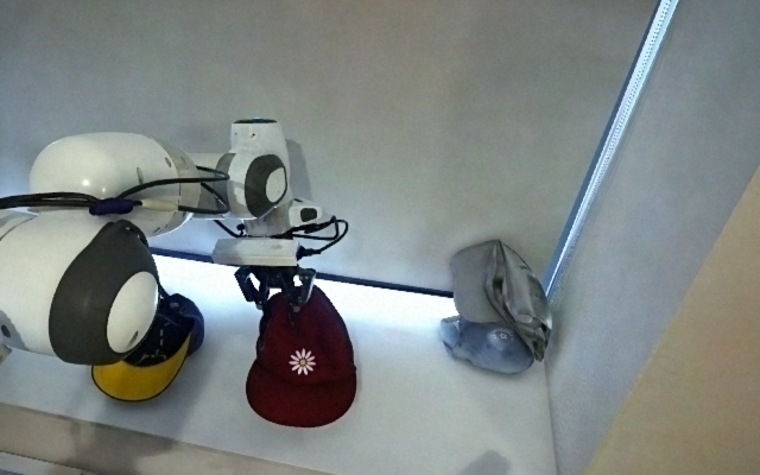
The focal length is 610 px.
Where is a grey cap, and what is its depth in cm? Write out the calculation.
Pixel: (492, 297)
Edge pixels: (451, 261), (552, 319)
Apparent size = √((552 - 451)² + (319 - 261)²) = 116 px
Physical size ≈ 23.5 cm
Depth = focal length × physical size / apparent size = 610 × 23.5 / 116 = 123.6 cm
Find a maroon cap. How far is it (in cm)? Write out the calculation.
Pixel: (323, 382)
Edge pixels: (256, 355), (353, 355)
Apparent size = 353 - 256 = 97 px
Physical size ≈ 17.6 cm
Depth = focal length × physical size / apparent size = 610 × 17.6 / 97 = 110.7 cm
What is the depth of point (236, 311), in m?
1.282
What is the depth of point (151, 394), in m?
1.053
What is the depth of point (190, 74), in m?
1.078
